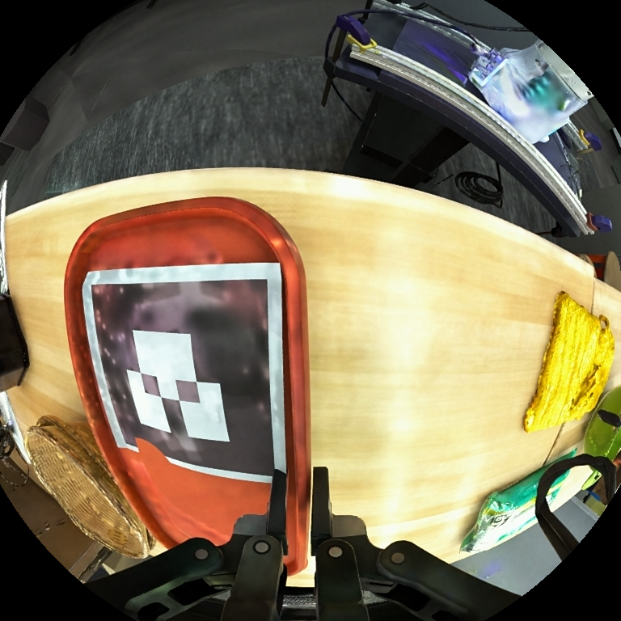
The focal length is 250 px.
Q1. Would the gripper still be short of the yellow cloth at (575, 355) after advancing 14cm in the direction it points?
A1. No

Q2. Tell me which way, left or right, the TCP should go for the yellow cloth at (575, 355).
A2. I'm going with right.

